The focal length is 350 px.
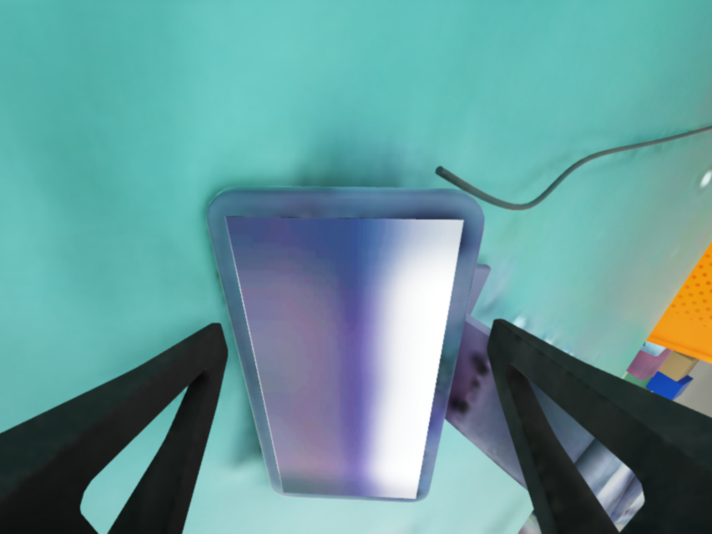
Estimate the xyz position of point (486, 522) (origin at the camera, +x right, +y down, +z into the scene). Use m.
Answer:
(0.181, 0.355, 0.485)

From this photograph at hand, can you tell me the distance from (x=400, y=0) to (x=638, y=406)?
0.123 meters

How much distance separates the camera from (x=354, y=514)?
0.262m

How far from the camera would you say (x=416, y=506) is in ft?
1.048

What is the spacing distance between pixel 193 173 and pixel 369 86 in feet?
0.207

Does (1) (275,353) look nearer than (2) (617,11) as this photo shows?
Yes

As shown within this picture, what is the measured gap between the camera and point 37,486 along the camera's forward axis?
5.0 centimetres

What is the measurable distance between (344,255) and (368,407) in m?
0.072

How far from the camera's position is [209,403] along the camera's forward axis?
0.104 m

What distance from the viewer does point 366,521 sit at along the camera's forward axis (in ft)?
0.915

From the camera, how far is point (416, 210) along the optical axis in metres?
0.098

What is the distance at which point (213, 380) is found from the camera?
0.107 metres

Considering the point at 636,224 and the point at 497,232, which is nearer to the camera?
the point at 497,232

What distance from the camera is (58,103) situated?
8.1cm

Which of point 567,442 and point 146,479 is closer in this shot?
point 146,479

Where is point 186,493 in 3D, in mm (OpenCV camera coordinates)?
(-45, 60, 92)

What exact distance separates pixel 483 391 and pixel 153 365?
0.380 ft
